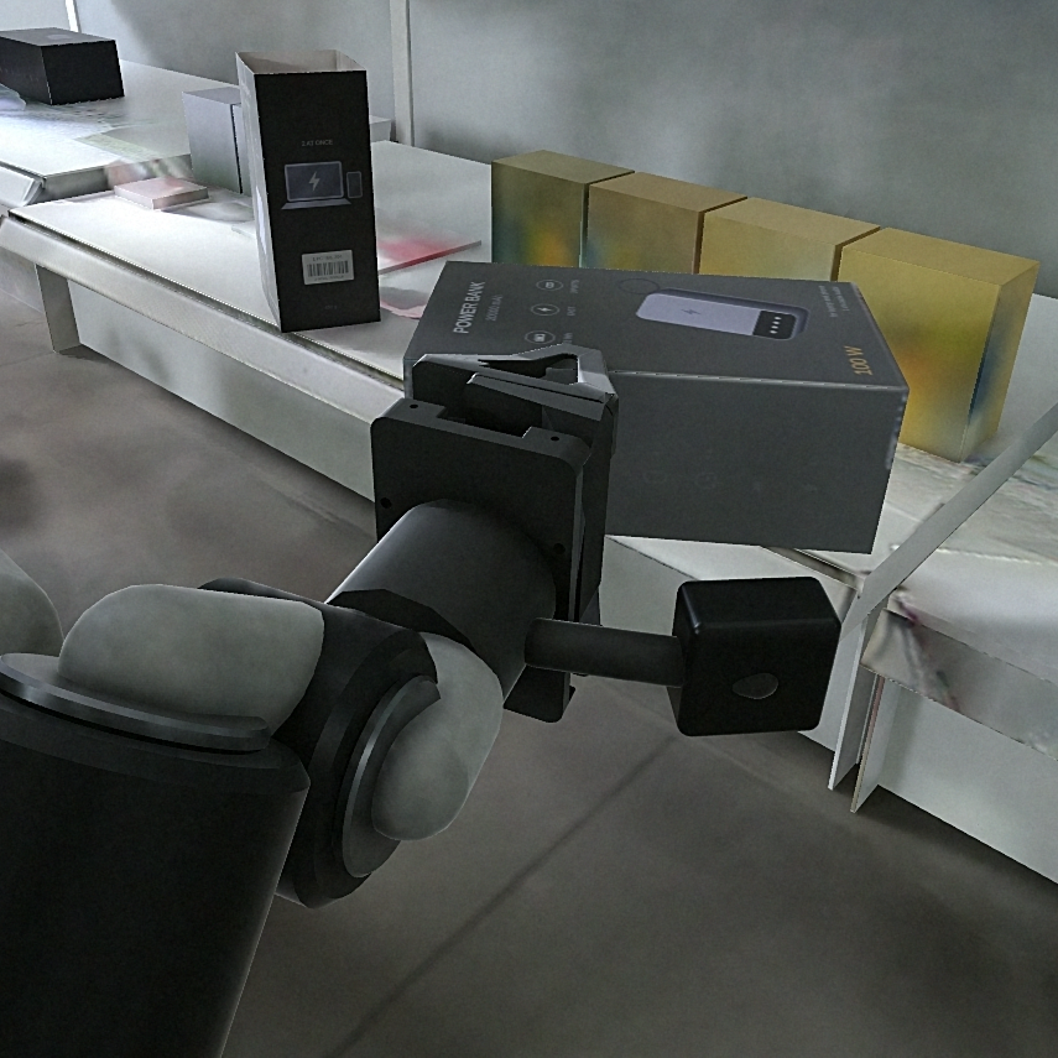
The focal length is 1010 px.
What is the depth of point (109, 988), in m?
0.137
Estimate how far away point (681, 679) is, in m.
0.279
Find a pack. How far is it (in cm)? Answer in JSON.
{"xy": [74, 66], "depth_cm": 132.2}
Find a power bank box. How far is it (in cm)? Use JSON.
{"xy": [321, 128], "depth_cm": 67.3}
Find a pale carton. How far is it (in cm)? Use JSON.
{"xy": [214, 108], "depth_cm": 103.2}
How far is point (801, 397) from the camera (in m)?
0.357
